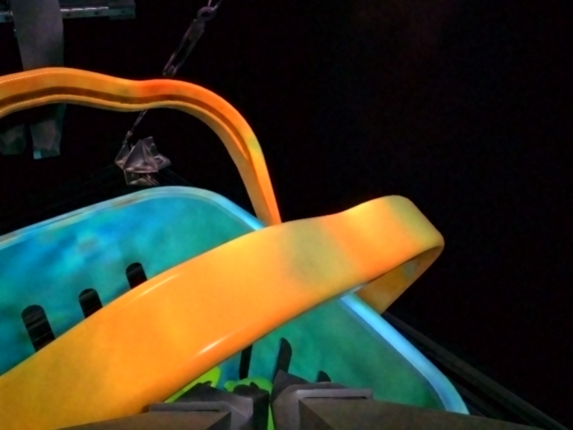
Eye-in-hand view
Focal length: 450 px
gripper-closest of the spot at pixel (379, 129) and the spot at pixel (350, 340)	the spot at pixel (350, 340)
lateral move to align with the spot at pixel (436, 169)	9.3 cm to the right
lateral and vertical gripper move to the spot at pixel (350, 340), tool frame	3.3 cm to the right / 2.9 cm down
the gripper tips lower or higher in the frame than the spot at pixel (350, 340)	lower
